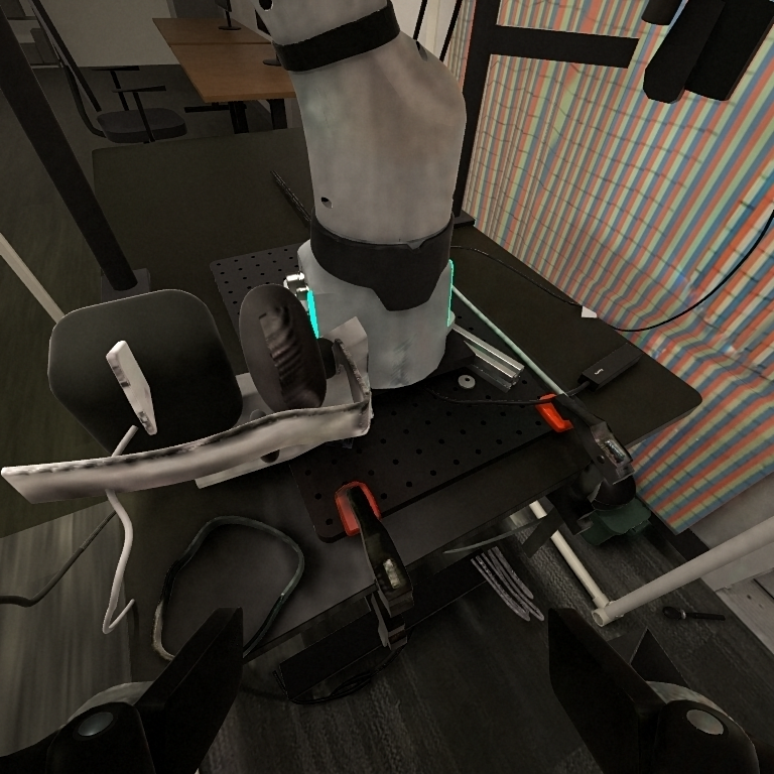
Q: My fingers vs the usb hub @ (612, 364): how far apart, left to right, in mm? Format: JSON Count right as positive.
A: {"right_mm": 262}
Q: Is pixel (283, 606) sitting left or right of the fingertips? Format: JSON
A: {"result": "left"}
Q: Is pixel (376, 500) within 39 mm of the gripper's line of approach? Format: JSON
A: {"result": true}
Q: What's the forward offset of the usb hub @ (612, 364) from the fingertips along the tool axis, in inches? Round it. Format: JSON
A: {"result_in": 13}
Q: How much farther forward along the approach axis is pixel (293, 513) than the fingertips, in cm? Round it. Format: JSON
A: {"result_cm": 22}
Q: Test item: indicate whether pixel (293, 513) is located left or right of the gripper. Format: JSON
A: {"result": "left"}
